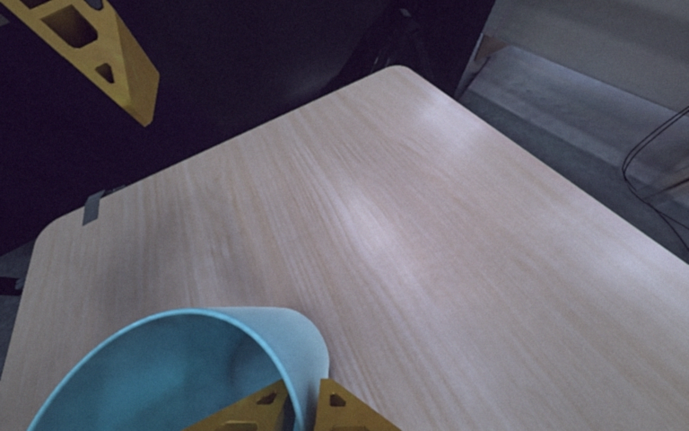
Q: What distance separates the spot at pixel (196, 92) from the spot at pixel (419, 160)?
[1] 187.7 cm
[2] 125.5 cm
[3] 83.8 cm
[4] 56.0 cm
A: [2] 125.5 cm
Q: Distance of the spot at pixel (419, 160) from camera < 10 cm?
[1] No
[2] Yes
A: [1] No
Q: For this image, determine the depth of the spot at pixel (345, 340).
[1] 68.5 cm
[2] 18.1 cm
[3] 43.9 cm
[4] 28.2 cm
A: [2] 18.1 cm
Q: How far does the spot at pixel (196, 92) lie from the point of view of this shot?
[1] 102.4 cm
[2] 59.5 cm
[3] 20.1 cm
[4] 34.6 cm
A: [1] 102.4 cm
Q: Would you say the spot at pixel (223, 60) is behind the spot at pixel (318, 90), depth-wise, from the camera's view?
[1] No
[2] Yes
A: [1] No
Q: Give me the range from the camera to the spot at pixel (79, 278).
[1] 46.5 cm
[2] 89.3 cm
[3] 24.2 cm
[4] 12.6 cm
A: [3] 24.2 cm
